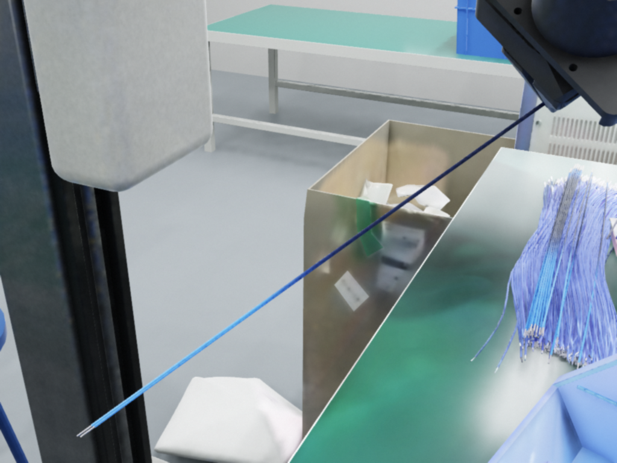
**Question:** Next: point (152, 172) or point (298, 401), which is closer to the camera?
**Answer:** Of point (298, 401) and point (152, 172), the one nearer the lens is point (152, 172).

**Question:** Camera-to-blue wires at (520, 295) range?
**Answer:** The blue wires at (520, 295) have a depth from the camera of 616 millimetres.

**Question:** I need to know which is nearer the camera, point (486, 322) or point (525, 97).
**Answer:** Of point (486, 322) and point (525, 97), the lower depth value goes to point (486, 322).

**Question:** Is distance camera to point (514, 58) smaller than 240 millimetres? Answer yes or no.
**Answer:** No.

